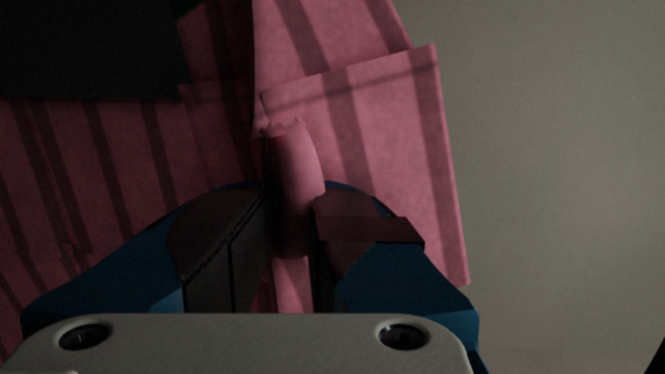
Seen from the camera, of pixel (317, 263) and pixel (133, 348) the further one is pixel (317, 263).
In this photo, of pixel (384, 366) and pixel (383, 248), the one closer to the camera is pixel (384, 366).
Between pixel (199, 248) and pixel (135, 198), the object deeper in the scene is pixel (135, 198).
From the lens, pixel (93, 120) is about 220 mm away.
